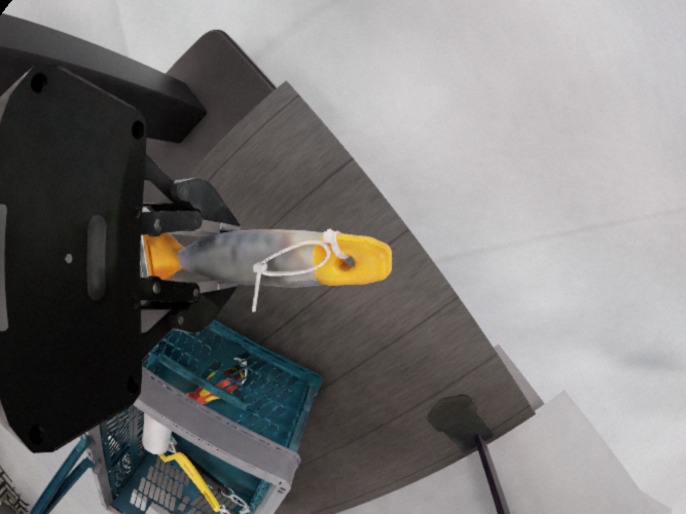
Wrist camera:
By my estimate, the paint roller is 31 cm from the camera.
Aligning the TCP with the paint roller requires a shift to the left.
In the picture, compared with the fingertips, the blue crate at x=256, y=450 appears lower.
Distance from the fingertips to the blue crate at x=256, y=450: 14 cm.
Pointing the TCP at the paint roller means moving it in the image down.
